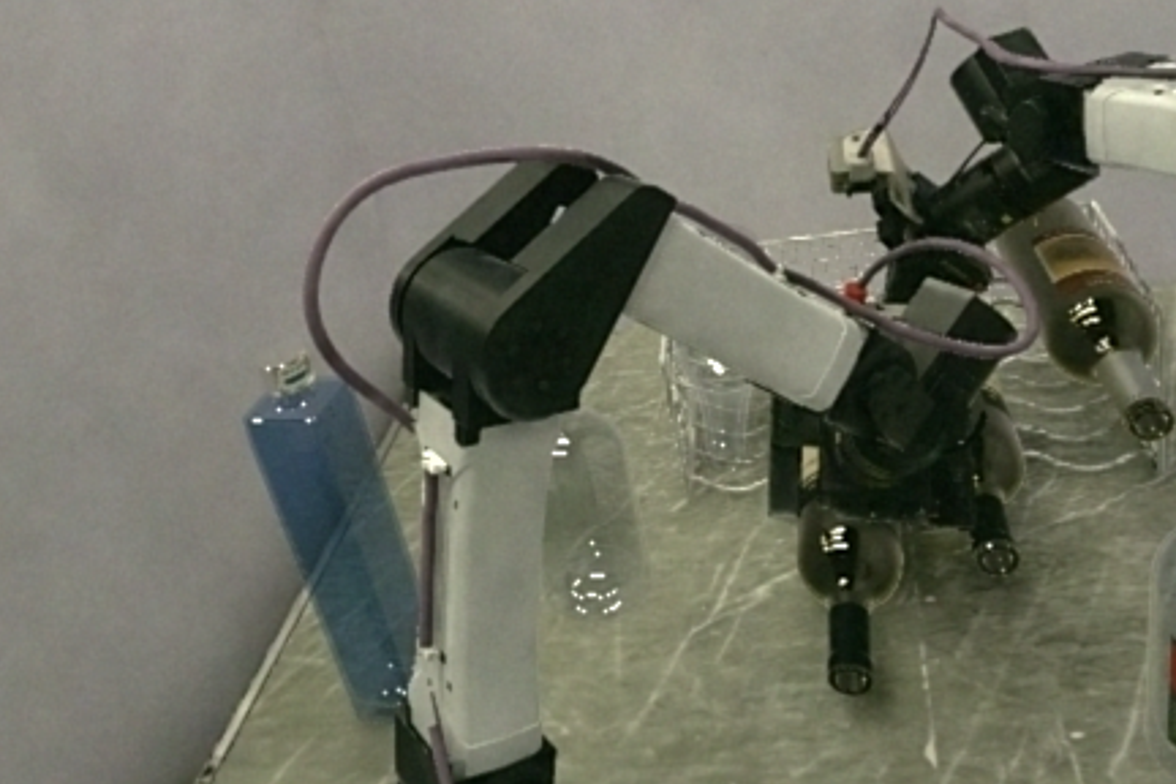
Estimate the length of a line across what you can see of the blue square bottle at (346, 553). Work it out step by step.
True size ≈ 7.8 cm
Opposite edges: (299, 569), (405, 534)
Size in the image = √((405 - 299)² + (569 - 534)²) = 112 px
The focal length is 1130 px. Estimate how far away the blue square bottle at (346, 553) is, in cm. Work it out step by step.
Depth = focal length · true size / size in the image = 1130 · 7.8 / 112 = 78.7 cm
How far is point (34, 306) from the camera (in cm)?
77.8
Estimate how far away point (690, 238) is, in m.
0.55
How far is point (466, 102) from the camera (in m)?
1.24
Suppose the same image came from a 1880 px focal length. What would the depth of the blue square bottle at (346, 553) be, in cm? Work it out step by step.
Depth = focal length · true size / size in the image = 1880 · 7.8 / 112 = 130.9 cm
